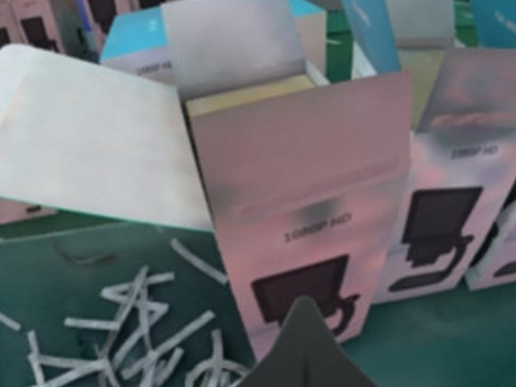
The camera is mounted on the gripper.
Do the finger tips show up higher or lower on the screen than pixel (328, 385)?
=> higher
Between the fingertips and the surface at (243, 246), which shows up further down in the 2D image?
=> the fingertips
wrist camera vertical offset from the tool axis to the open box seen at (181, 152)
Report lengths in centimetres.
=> up: 1.0
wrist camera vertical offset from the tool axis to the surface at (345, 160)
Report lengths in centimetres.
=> up: 2.0
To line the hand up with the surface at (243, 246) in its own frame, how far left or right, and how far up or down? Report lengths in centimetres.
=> left: 2.9, down: 2.7
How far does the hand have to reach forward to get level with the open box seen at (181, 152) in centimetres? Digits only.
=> 11.1
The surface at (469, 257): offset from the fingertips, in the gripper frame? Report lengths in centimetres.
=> right: 17.6, down: 13.3, forward: 20.6
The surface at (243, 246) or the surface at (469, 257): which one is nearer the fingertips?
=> surface at (243, 246)
